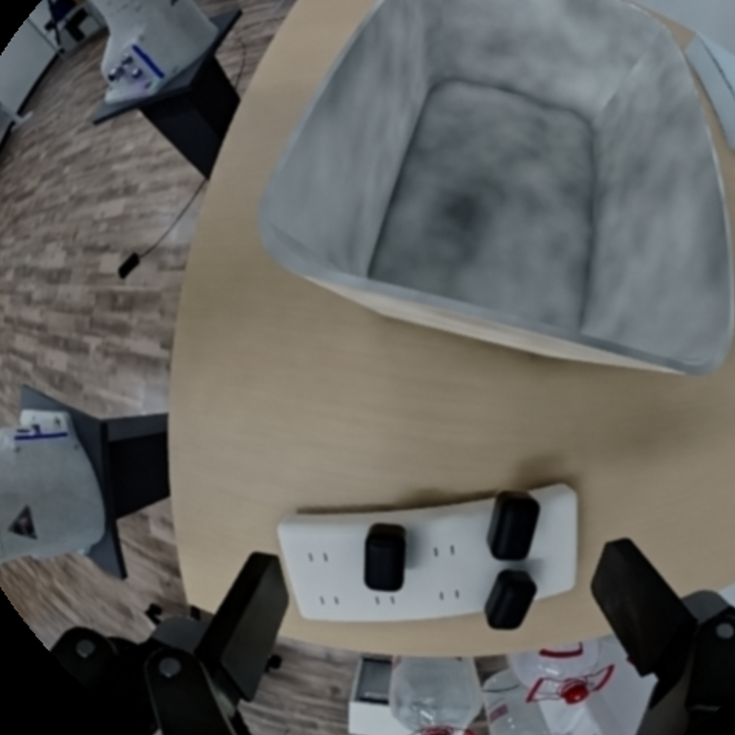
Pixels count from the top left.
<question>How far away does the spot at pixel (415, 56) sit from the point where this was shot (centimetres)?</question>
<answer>approximately 19.6 centimetres</answer>
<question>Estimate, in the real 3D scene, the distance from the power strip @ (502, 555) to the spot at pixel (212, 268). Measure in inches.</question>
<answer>approximately 13.0 inches</answer>
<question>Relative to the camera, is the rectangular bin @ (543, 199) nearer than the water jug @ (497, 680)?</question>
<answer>yes</answer>
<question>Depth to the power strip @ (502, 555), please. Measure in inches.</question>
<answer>approximately 7.4 inches</answer>
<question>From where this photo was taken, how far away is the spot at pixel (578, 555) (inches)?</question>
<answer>approximately 9.2 inches</answer>
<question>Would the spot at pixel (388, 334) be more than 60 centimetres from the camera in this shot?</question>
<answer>no</answer>
